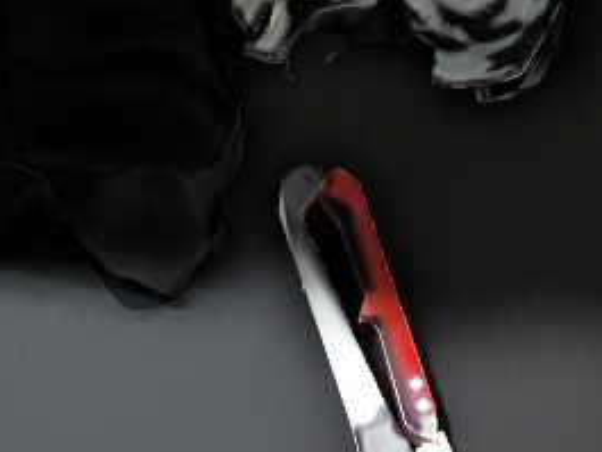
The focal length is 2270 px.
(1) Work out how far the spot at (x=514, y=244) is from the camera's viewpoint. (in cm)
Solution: 54.0cm.
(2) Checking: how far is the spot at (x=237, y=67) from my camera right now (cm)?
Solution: 56.2cm.
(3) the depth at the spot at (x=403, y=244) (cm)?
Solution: 54.1cm.
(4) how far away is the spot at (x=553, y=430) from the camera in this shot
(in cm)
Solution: 52.0cm.
